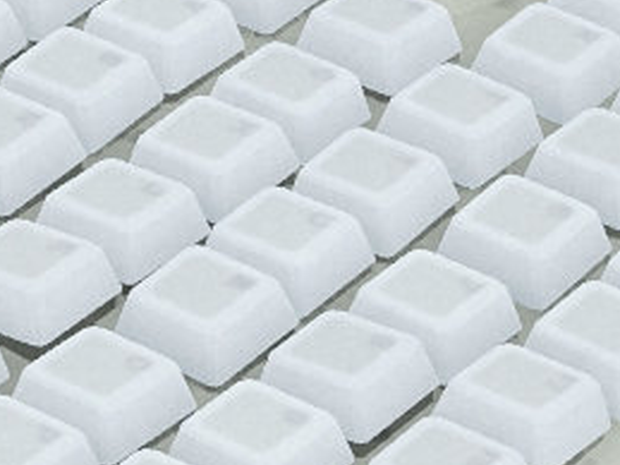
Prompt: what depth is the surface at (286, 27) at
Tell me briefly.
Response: That's 59.0 centimetres.

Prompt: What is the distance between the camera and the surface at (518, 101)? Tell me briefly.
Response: The depth is 57.1 centimetres.

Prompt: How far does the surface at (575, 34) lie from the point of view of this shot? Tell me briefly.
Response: About 58.5 centimetres.

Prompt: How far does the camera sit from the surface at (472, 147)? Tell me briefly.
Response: I'd say 56.4 centimetres.

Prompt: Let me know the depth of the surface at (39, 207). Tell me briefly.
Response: Around 55.4 centimetres.

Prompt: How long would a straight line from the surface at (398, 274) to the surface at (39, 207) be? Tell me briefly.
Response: Estimated: 4.5 centimetres.

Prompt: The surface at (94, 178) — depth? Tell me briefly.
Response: Close to 55.0 centimetres.

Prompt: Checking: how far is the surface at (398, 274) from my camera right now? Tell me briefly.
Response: Looks like 54.2 centimetres.

